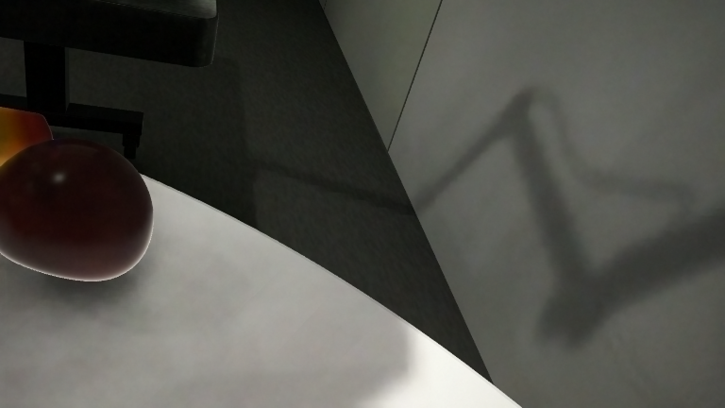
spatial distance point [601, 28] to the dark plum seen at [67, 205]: 3.3 feet
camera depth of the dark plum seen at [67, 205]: 0.6 feet
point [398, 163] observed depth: 5.9 feet
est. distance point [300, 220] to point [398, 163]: 1.4 feet
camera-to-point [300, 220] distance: 4.9 feet
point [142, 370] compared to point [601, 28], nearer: point [142, 370]
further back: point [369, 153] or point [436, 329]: point [369, 153]
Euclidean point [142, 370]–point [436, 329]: 3.9 feet
